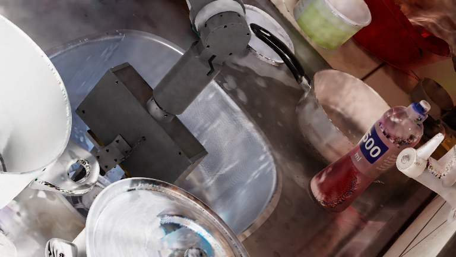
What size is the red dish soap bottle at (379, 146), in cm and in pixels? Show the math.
Real size ≈ 21.5 cm
Edges: (319, 202), (428, 102)
Size in pixels = √((428 − 319)² + (202 − 102)²) = 148 px
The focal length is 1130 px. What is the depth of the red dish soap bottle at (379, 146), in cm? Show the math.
Distance = focal length × real size ÷ size in pixels = 1130 × 21.5 ÷ 148 = 164.2 cm
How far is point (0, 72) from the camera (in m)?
1.269
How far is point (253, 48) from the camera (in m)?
1.780
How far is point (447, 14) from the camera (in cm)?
201.6
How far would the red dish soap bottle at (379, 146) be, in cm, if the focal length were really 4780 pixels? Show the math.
Distance = focal length × real size ÷ size in pixels = 4780 × 21.5 ÷ 148 = 694.4 cm
